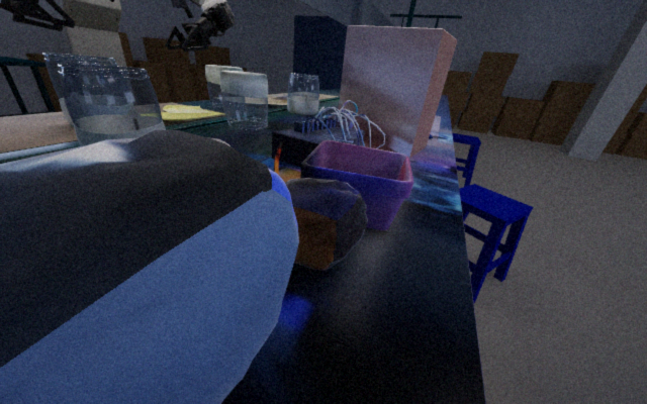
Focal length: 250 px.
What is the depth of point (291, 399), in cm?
18.9
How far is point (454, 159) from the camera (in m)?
0.811
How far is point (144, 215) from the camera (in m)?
0.088
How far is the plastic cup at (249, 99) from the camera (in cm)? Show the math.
Actual span ≈ 15.5 cm
Endpoints: (222, 99), (267, 99)
Span in pixels = 267 - 222 = 45 px
Depth = focal length × actual span / span in pixels = 250 × 15.5 / 45 = 86.1 cm
